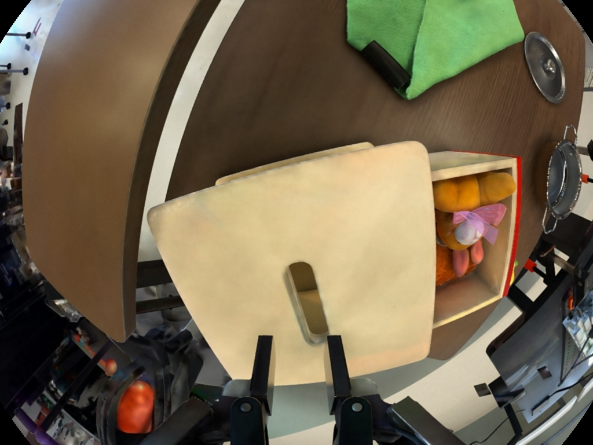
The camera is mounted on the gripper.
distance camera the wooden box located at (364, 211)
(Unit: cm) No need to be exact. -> That's 11 cm.
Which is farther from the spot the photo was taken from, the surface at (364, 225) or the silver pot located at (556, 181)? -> That's the silver pot located at (556, 181).
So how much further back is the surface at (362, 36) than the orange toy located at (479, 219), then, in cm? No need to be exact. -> Just about 6 cm.
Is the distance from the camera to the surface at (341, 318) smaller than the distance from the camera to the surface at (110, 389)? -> Yes
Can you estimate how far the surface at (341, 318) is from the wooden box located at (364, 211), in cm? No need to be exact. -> The distance is about 6 cm.
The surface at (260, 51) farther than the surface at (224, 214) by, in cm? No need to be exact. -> Approximately 7 cm.
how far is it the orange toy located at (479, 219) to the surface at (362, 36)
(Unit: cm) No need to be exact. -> Around 18 cm.
